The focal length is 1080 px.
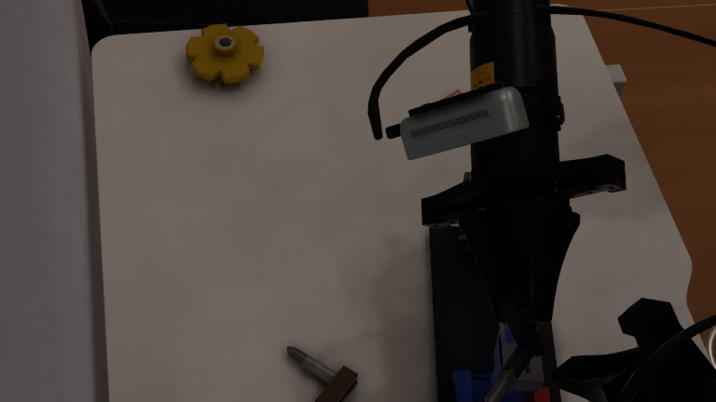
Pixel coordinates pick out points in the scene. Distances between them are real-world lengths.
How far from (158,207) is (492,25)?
1.687 feet

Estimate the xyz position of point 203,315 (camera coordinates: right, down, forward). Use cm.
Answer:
(-14.7, 11.0, 103.4)

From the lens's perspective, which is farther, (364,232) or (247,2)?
(247,2)

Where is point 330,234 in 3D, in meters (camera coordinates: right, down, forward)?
(-0.028, 0.035, 1.103)

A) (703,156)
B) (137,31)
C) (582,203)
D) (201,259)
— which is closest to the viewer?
(201,259)

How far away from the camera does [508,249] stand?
0.69 metres

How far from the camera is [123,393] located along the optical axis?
97.8 cm

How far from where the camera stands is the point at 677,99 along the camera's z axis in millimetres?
2295

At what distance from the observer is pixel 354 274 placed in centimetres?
107.6

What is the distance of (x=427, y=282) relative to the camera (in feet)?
3.53

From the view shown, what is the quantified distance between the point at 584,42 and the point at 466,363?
48.3 cm

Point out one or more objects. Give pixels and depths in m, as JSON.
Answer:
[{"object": "brown slotted block", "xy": [338, 389], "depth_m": 0.975}, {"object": "drive wheel", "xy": [220, 45], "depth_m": 1.219}]

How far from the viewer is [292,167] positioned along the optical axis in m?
1.15

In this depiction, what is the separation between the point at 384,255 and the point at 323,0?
76.5cm

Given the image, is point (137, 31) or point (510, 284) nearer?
point (510, 284)

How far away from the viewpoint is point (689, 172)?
2.17 meters

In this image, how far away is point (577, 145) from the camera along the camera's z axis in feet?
3.95

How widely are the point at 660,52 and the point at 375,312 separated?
1540 millimetres
